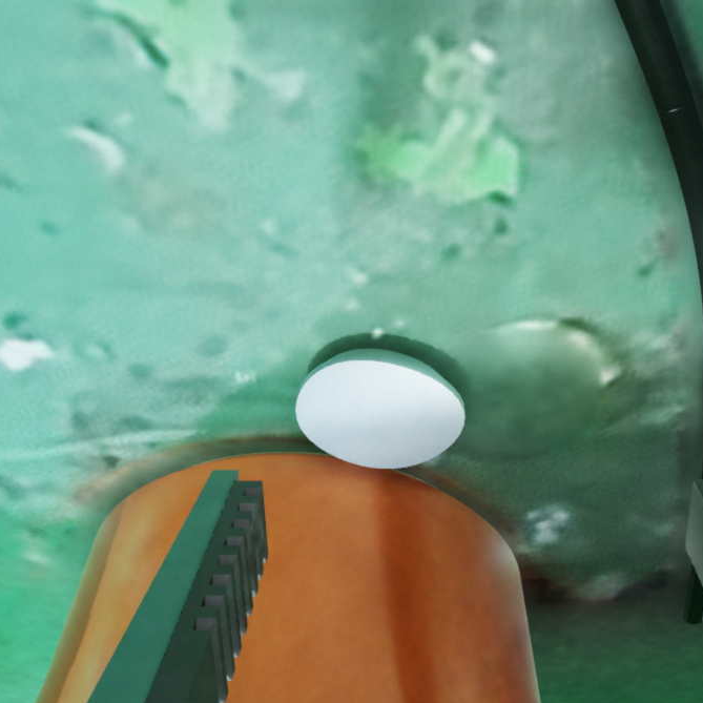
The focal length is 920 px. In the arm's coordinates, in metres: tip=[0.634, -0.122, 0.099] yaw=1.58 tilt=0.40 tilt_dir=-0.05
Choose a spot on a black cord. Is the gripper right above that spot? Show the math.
Black cord: pixel (677, 130)
Going straight down, the gripper lands at: (472, 193)
Offset right in the picture: about 0.037 m
Offset up in the picture: about 0.018 m
Picture right, in the arm's axes = (cos(yaw), sin(yaw)) = (cos(1.58), sin(1.58)) = (-0.009, 1.000)
Picture up, in the arm's axes = (-sin(yaw), cos(yaw)) = (-1.000, -0.009)
Move = offset right * picture right + offset up * picture up = 0.037 * (-0.009, 1.000) + 0.018 * (-1.000, -0.009) = (-0.018, 0.037) m
Target = tip + move = (0.634, -0.122) + (-0.018, 0.037) = (0.616, -0.085) m
Distance to move = sqrt((-0.018)^2 + 0.037^2) = 0.041 m
Lined up (within 0.02 m)? 0.041 >= 0.02, so no
